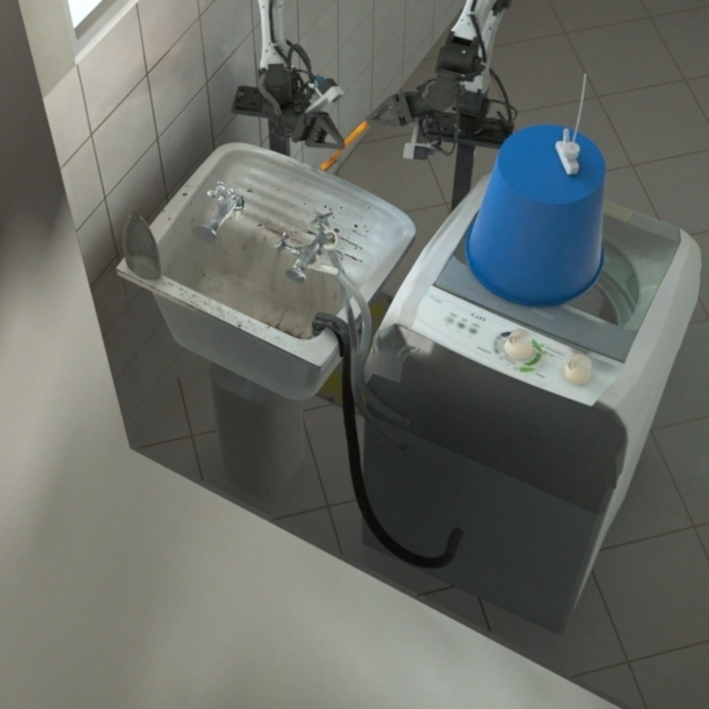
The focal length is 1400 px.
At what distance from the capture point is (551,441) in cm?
279.7

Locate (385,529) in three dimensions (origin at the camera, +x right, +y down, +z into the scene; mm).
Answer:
(76, 435, 3468)

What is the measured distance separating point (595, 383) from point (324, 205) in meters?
0.84

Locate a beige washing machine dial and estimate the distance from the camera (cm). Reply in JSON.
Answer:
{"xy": [522, 349], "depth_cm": 274.1}

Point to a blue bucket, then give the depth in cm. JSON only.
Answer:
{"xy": [522, 259], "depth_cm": 278.4}

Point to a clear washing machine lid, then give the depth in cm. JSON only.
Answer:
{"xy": [612, 312], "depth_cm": 286.1}

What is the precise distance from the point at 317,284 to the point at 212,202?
1.028 ft

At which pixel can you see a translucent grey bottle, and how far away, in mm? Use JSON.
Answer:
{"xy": [135, 230], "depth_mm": 2933}

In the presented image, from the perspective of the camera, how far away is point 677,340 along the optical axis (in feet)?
9.64

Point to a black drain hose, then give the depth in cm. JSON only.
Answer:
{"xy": [359, 494], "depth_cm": 332.3}

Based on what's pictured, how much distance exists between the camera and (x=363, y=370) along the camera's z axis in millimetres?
2927

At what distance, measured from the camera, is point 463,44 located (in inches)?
114.02

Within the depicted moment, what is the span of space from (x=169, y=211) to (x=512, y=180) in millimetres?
869

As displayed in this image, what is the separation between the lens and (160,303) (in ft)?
10.37

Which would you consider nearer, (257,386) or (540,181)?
(540,181)

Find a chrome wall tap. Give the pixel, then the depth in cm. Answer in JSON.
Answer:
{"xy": [206, 230], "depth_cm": 274.7}

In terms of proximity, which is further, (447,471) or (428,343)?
(447,471)

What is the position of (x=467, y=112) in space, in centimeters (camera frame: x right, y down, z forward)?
(25.8, -55.1, 317.7)

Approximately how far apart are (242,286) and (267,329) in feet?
1.44

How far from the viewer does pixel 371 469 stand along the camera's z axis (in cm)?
325.3

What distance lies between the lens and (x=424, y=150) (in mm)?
2931

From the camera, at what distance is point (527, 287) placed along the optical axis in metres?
2.83

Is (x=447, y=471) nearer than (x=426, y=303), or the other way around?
(x=426, y=303)
